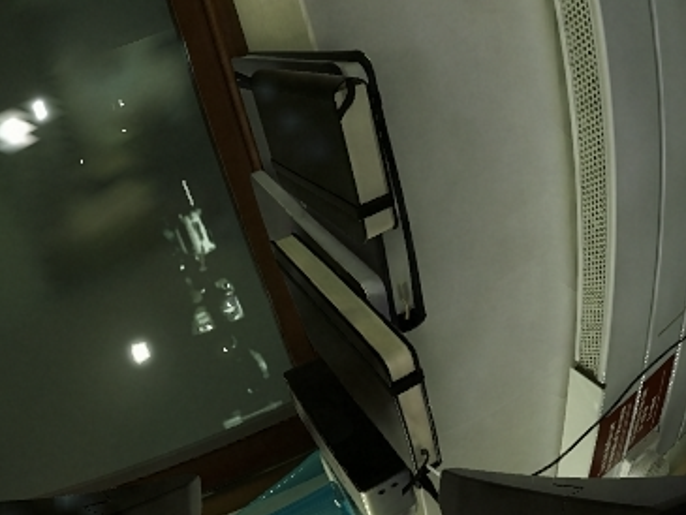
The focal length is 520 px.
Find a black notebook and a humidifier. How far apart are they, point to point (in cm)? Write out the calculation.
Black notebook: at (324, 171), depth ≈ 22.0 cm
Humidifier: at (301, 504), depth ≈ 41.5 cm
Difference across the image ≈ 30.2 cm
Depth difference = 41.5 - 22.0 = 19.5 cm
Total distance = √(difference across the image² + depth difference²) = √(30.2² + 19.5²) = 35.9 cm
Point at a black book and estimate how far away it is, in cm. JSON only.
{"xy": [386, 373], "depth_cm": 19.9}
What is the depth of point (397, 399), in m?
0.206
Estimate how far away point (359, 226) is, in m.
0.204
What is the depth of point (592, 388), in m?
0.393
